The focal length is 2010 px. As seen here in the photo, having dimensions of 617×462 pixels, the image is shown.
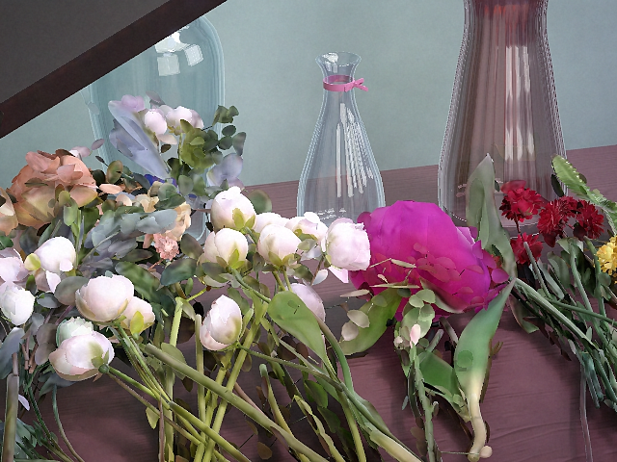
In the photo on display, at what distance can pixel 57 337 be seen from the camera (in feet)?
4.174

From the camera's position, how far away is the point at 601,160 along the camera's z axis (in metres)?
1.725

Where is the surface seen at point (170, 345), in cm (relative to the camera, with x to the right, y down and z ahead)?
(-9.0, 7.4, 129.9)

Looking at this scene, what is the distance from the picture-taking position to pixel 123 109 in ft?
4.759

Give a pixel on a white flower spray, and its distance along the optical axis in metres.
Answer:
(17, 300), 1.266 metres

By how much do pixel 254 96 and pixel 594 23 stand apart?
303 mm

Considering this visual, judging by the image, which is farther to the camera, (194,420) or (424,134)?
(424,134)

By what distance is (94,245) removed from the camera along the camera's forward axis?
1.328 meters

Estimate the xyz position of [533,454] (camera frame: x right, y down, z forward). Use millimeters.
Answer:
(141, 140, 1252)

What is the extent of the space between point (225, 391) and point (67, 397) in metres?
0.131

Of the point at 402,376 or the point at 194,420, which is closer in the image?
the point at 194,420

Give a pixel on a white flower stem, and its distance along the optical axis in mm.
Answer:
(118,310), 1271 mm

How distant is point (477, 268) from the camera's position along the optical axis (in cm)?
136.8

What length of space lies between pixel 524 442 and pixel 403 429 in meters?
0.078

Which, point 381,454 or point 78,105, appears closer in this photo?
point 381,454

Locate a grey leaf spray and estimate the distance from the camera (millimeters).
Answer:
(142,142), 1432 millimeters

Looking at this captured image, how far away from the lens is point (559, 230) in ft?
4.970

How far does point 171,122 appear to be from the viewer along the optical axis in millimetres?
1462

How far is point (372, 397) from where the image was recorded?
1329mm

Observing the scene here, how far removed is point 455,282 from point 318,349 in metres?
0.153
